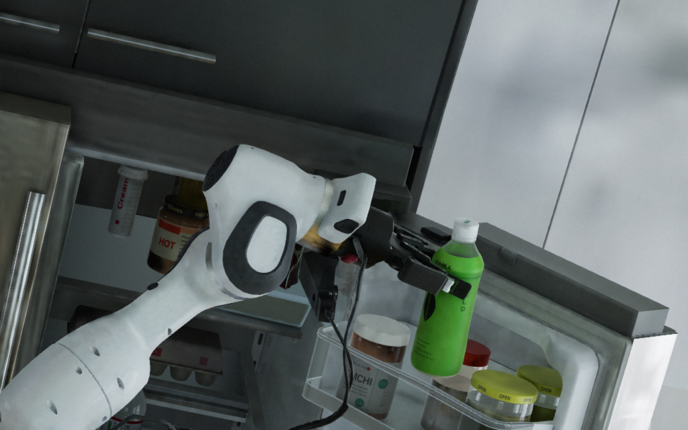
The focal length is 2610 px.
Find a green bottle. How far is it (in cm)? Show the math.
Location: (447, 319)
Edges: (432, 376), (462, 241)
Span in the image = √((462 - 432)² + (376 - 241)²) = 138 px
Actual span ≈ 17.7 cm
Depth = focal length × actual span / span in the image = 2610 × 17.7 / 138 = 334.8 cm
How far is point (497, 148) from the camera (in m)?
4.030
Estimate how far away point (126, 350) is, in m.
3.020
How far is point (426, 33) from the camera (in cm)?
353.8
